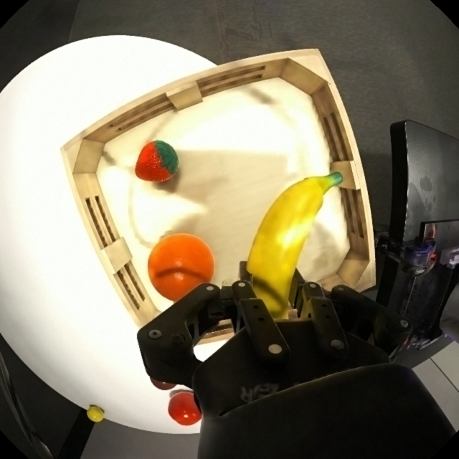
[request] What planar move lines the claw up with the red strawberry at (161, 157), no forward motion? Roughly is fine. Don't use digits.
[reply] Left: ten centimetres, up: ten centimetres.
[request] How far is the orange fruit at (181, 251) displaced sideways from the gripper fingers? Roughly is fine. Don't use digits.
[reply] Left: seven centimetres.
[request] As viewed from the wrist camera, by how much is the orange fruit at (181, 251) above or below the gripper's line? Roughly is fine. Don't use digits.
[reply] Up: one centimetre.
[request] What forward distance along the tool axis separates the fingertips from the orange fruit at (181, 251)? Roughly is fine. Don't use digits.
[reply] Two centimetres.
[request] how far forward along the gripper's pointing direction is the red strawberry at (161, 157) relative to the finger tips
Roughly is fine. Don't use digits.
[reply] Four centimetres.
